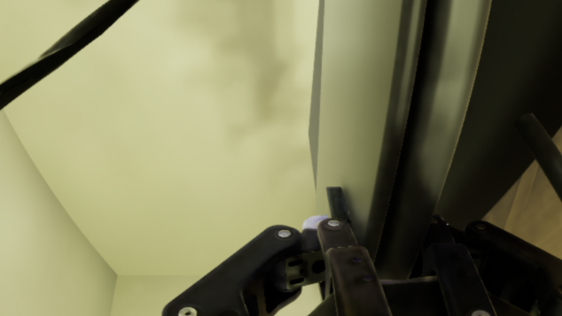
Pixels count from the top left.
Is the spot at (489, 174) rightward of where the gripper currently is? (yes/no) yes
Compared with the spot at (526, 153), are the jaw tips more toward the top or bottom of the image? bottom
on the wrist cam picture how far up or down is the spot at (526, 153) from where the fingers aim up by 2.5 cm
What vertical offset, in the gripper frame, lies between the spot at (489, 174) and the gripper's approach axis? up by 0.9 cm
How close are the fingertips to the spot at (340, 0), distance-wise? roughly 10.8 cm
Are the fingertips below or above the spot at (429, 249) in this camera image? above
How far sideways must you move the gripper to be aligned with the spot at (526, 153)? right by 9.8 cm
